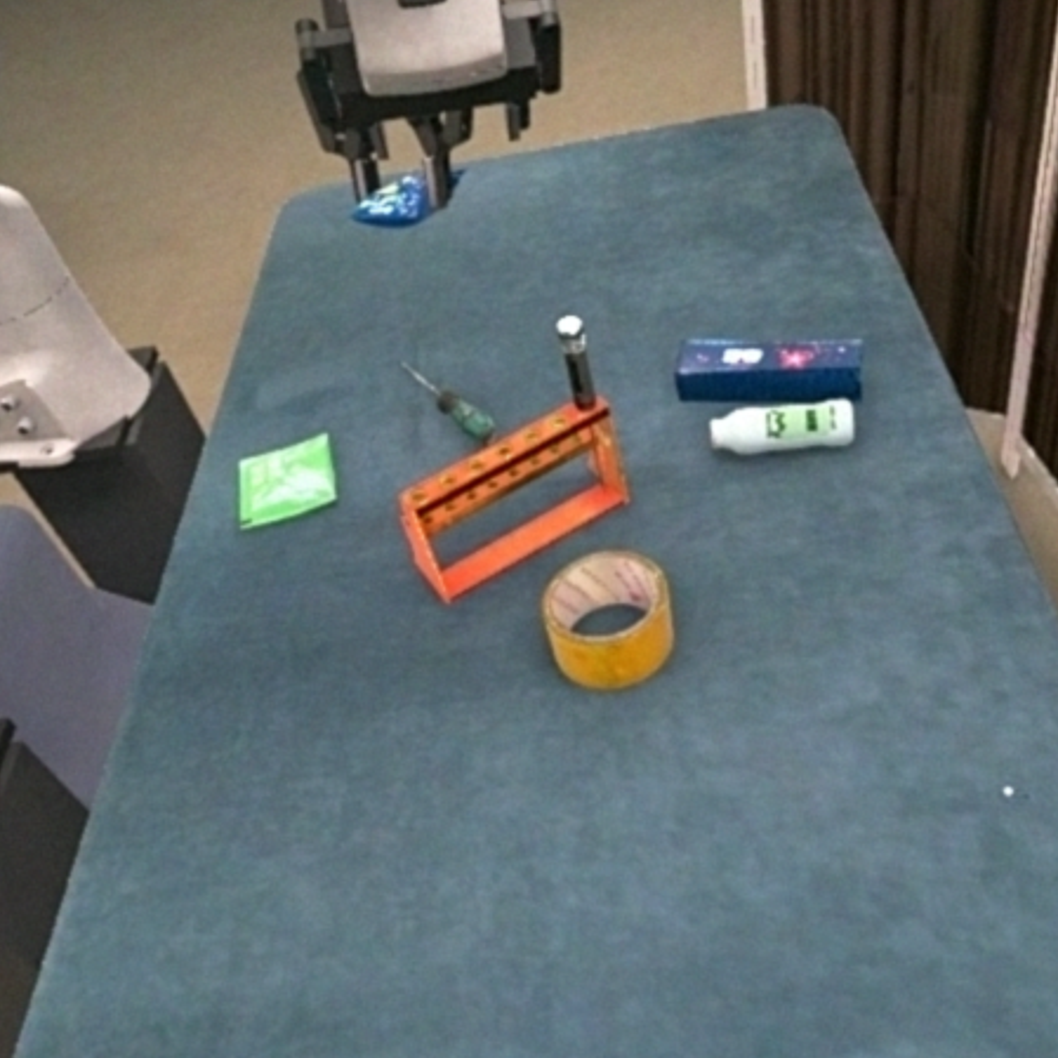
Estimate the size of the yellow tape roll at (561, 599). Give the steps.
Actual size ≈ 10.0 cm
Endpoints: (593, 554), (626, 685)
Size in pixels = √((626 - 593)² + (685 - 554)²) = 135 px
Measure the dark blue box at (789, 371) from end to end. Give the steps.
Actual size ≈ 16.1 cm
Endpoints: (674, 371), (862, 371)
Size in pixels = 862 - 674 = 188 px
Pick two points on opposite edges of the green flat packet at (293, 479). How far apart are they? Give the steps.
Actual size ≈ 8.8 cm
Endpoints: (240, 496), (331, 467)
Size in pixels = √((331 - 240)² + (496 - 467)²) = 96 px
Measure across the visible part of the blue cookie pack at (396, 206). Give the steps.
Actual size ≈ 5.3 cm
Endpoints: (358, 222), (425, 195)
Size in pixels = √((425 - 358)² + (222 - 195)²) = 72 px
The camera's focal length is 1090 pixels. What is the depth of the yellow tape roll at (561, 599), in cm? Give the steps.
Depth = focal length × actual size / size in pixels = 1090 × 10.0 / 135 = 80.7 cm
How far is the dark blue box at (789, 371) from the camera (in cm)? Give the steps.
Depth = focal length × actual size / size in pixels = 1090 × 16.1 / 188 = 93.3 cm
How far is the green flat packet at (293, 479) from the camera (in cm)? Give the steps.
Depth = focal length × actual size / size in pixels = 1090 × 8.8 / 96 = 99.9 cm
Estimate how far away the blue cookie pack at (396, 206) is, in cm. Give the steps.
Depth = focal length × actual size / size in pixels = 1090 × 5.3 / 72 = 80.2 cm
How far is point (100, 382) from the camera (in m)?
1.087
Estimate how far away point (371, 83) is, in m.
0.469
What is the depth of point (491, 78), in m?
0.481
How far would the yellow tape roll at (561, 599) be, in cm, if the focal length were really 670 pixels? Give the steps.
Depth = focal length × actual size / size in pixels = 670 × 10.0 / 135 = 49.6 cm
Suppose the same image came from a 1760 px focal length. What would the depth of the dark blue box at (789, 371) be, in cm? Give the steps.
Depth = focal length × actual size / size in pixels = 1760 × 16.1 / 188 = 150.7 cm
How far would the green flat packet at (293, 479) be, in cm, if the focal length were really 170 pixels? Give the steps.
Depth = focal length × actual size / size in pixels = 170 × 8.8 / 96 = 15.6 cm
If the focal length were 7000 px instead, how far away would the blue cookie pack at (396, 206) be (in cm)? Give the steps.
Depth = focal length × actual size / size in pixels = 7000 × 5.3 / 72 = 515.3 cm
